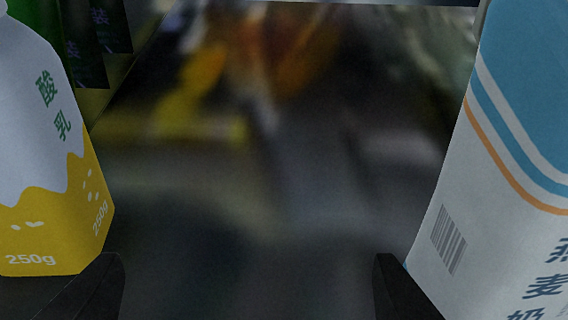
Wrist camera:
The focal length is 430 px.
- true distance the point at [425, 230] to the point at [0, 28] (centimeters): 16.2
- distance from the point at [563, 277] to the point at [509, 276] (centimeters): 1.6
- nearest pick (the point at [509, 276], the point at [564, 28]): point at [564, 28]
